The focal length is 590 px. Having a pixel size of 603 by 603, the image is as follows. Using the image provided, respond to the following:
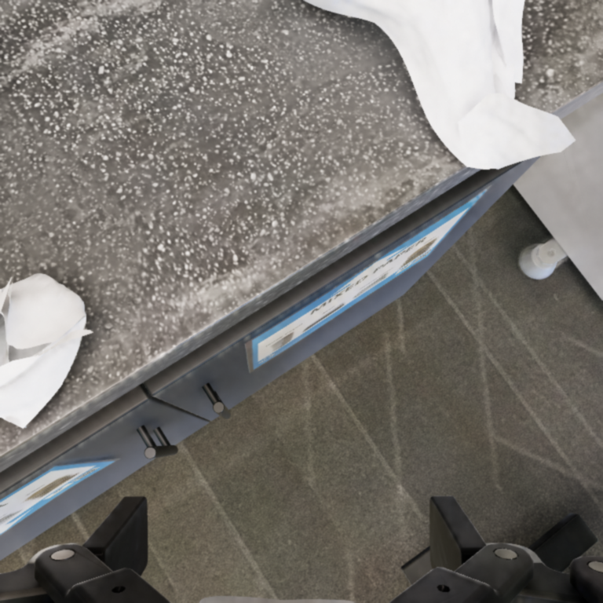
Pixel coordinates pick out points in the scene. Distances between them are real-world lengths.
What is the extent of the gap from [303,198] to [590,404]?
1082 millimetres

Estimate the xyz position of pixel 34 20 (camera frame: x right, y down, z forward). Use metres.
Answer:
(-0.167, -0.176, 0.370)

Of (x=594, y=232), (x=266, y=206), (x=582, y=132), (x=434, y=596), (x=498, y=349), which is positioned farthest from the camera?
(x=498, y=349)

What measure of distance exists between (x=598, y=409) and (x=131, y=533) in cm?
125.2

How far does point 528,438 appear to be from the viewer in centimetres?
119.3

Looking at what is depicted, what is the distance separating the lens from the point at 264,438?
115.9 cm

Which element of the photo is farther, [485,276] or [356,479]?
[485,276]

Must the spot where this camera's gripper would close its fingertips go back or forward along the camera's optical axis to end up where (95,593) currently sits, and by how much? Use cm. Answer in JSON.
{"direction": "back", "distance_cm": 8.3}

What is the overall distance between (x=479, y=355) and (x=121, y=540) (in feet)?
3.780

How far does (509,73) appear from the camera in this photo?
361mm

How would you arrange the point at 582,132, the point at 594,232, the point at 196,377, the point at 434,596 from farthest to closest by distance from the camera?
the point at 594,232, the point at 582,132, the point at 196,377, the point at 434,596

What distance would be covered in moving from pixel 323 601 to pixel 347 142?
0.968 feet

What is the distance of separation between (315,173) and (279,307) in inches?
7.29

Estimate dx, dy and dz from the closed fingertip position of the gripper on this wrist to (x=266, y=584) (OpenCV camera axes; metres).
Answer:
(-0.061, 0.456, 0.905)

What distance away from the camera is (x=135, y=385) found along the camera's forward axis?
352mm

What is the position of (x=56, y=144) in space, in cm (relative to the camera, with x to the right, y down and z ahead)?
(-14.6, -9.3, 35.2)

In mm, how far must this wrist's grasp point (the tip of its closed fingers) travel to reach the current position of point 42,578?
84

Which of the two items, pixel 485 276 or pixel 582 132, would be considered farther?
pixel 485 276

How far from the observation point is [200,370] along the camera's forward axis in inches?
20.79

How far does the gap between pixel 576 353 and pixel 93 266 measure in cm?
114.8

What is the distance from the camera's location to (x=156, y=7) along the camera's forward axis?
378 mm

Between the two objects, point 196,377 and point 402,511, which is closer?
point 196,377

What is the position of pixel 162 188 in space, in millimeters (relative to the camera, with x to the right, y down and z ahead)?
(-82, -67, 350)

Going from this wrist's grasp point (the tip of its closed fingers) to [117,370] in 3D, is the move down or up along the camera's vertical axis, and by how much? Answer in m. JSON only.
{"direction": "up", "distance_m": 0.030}

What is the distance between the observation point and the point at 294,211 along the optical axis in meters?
0.353

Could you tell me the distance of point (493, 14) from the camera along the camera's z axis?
0.361 m

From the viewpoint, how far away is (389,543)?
1.128m
